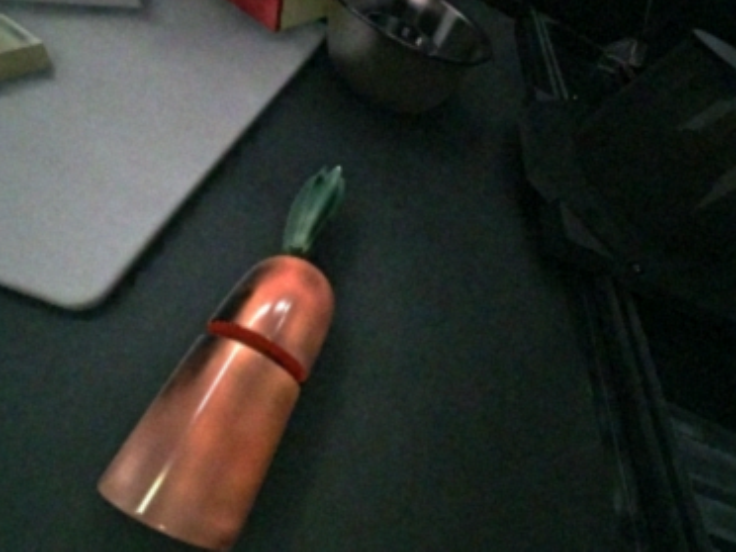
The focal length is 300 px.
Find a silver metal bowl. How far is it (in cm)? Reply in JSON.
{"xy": [416, 74], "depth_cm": 19.3}
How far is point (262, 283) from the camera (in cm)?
9.2
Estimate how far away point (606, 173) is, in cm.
19.2
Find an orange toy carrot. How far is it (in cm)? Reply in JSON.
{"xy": [198, 489], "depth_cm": 6.3}
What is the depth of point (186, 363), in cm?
8.0
